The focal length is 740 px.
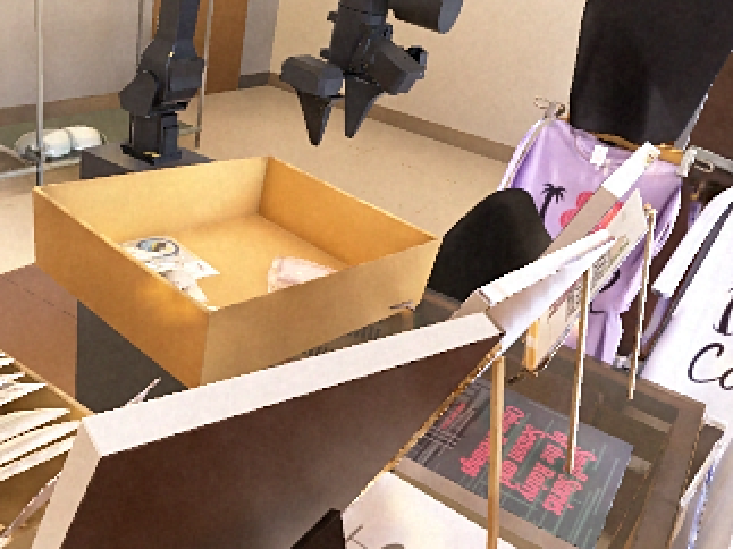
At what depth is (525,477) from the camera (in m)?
0.548

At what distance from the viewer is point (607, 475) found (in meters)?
0.572

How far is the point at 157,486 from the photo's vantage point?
0.565 feet

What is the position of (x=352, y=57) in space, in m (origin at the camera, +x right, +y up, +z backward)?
(-0.018, 0.240, -0.833)

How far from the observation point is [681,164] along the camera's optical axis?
4.679 ft

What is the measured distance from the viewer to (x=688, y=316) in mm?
1507

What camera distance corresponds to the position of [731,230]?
1.426 meters

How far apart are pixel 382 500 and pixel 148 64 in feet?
2.325

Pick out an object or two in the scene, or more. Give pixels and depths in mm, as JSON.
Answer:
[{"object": "open box", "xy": [243, 214], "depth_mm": 904}]

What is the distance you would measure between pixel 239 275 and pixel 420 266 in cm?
18.8

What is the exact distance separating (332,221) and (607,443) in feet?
1.270

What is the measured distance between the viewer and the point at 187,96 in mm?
1014

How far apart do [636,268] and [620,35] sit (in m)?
0.444

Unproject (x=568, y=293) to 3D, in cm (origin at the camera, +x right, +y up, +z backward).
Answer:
(18.4, -1.9, -70.3)

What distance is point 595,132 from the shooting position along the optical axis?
1493 mm
